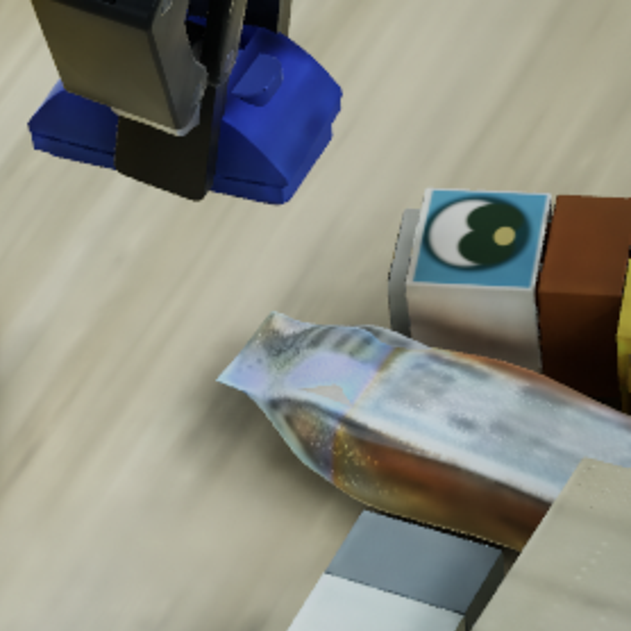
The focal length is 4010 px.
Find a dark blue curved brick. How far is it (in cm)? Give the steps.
Pixel: (264, 160)
Endpoints: (260, 202), (295, 43)
Apparent size = sqrt((295 - 260)**2 + (202 - 43)**2) = 163 px
Real size ~ 3.7 cm
Depth = focal length * real size / apparent size = 4010 * 3.7 / 163 = 91.0 cm
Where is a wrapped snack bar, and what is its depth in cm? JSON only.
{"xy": [382, 402], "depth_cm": 87.0}
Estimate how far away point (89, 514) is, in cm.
88.9
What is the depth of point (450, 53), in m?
0.98
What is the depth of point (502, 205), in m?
0.89
